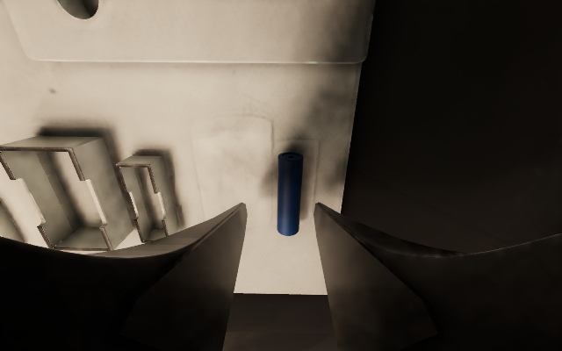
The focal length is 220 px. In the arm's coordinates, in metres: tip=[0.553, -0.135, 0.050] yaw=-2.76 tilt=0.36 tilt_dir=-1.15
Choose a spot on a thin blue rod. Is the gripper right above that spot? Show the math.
Thin blue rod: at (288, 162)
Going straight down, the gripper lands at: (280, 204)
Offset right in the picture ≈ 0.004 m
Offset up in the picture ≈ 0.027 m
Picture right, in the arm's axes = (cos(yaw), sin(yaw)) = (cos(-2.76), sin(-2.76)) = (-0.928, -0.372)
Picture up, in the arm's axes = (-sin(yaw), cos(yaw)) = (0.372, -0.928)
Move = offset right × picture right + offset up × picture up = 0.004 × (-0.928, -0.372) + 0.027 × (0.372, -0.928) = (0.006, -0.027) m
Target = tip + move = (0.553, -0.135) + (0.006, -0.027) = (0.559, -0.162) m
Length of the move = √(0.006² + (-0.027)²) = 0.028 m
Lined up (within 0.02 m)? 0.028 ≥ 0.02, so no
